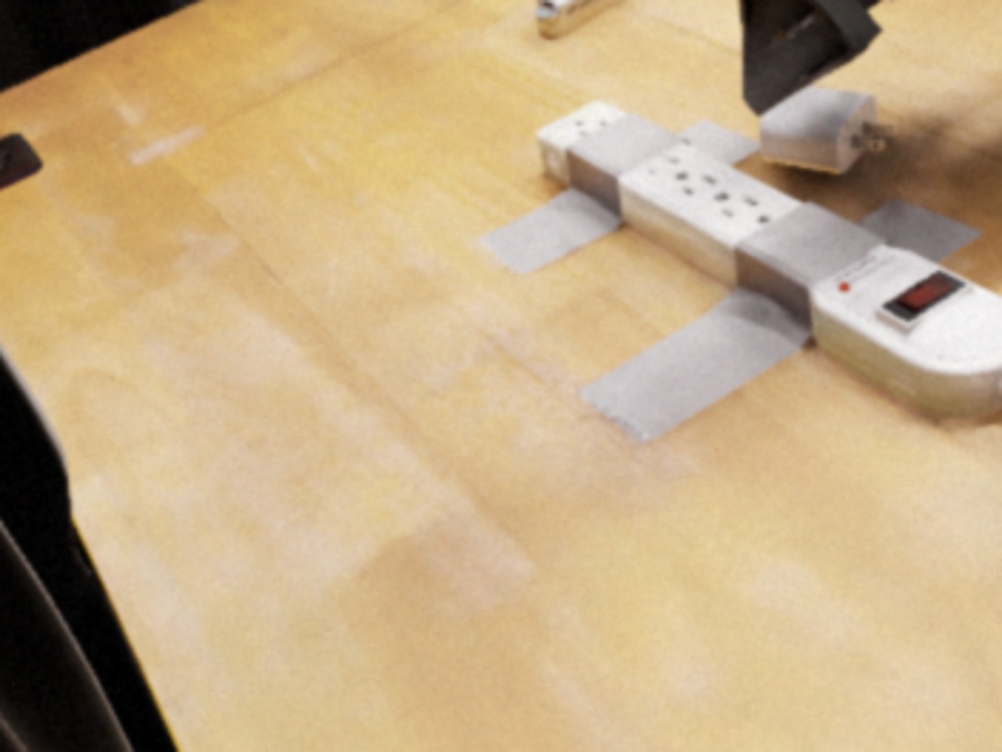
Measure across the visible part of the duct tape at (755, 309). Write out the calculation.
Physical span ~ 5.3 cm
Edge pixels: (736, 245), (800, 347)
Apparent span = sqrt((800 - 736)**2 + (347 - 245)**2) = 120 px
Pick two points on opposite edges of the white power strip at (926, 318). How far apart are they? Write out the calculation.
Physical span ~ 5.3 cm
Edge pixels: (890, 392), (950, 272)
Apparent span = sqrt((950 - 890)**2 + (392 - 272)**2) = 134 px
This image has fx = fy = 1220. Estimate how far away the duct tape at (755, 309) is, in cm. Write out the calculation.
Distance = focal length * physical span / apparent span = 1220 * 5.3 / 120 = 53.9 cm
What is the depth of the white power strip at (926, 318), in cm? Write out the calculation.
Distance = focal length * physical span / apparent span = 1220 * 5.3 / 134 = 48.3 cm
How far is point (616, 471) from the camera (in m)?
0.496
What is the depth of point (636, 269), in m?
0.593
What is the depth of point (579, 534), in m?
0.476
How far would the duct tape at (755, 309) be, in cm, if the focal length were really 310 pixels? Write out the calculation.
Distance = focal length * physical span / apparent span = 310 * 5.3 / 120 = 13.7 cm
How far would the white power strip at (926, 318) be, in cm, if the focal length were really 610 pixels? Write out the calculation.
Distance = focal length * physical span / apparent span = 610 * 5.3 / 134 = 24.1 cm
